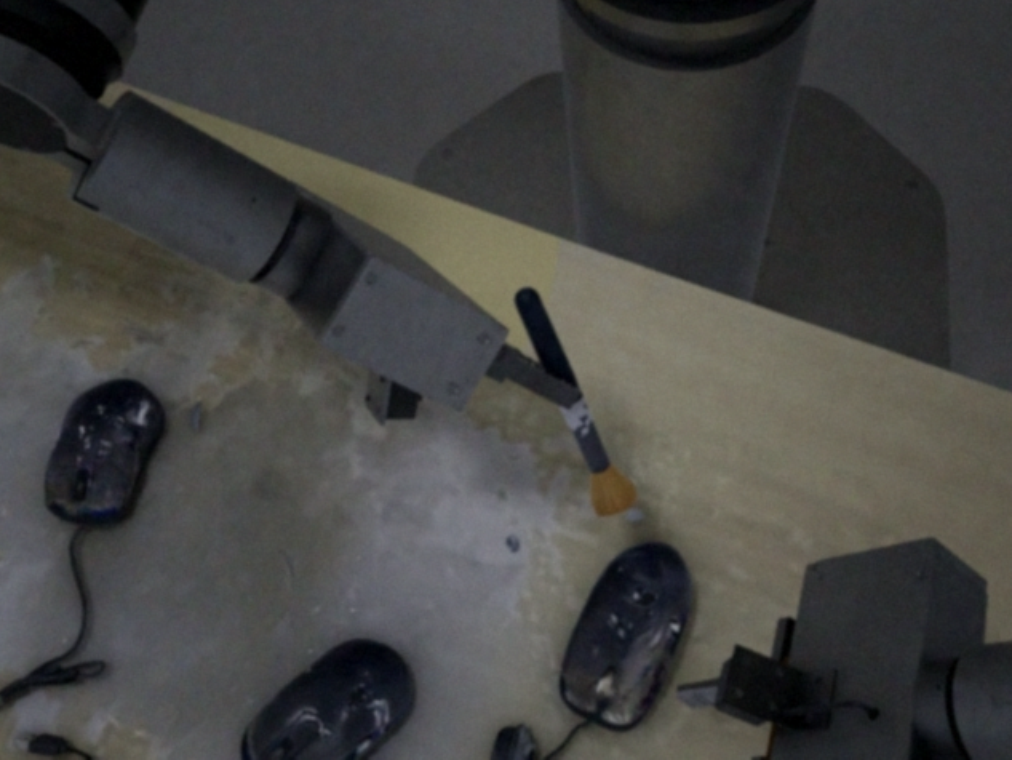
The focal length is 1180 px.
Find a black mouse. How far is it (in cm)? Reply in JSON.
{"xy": [354, 680], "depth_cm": 69.0}
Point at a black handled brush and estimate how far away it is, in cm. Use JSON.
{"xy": [552, 354], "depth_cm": 60.8}
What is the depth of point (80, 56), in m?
0.462
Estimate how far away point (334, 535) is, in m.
0.759
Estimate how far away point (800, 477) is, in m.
0.761
